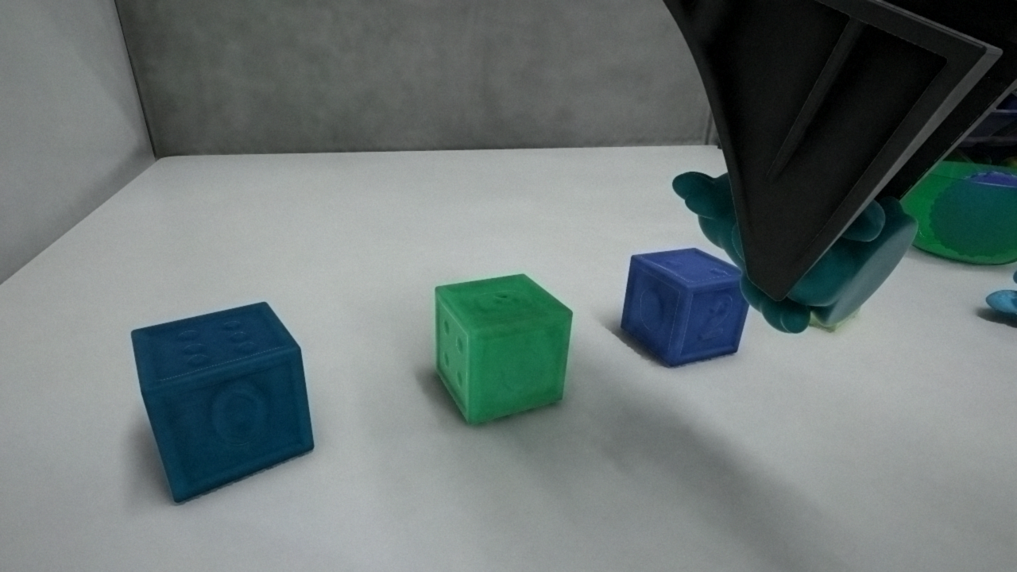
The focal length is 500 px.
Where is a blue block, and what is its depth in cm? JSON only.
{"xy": [220, 369], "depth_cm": 18.7}
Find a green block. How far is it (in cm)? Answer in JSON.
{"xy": [522, 357], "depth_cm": 24.1}
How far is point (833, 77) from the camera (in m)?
0.12
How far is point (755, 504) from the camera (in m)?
0.21
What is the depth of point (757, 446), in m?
0.24
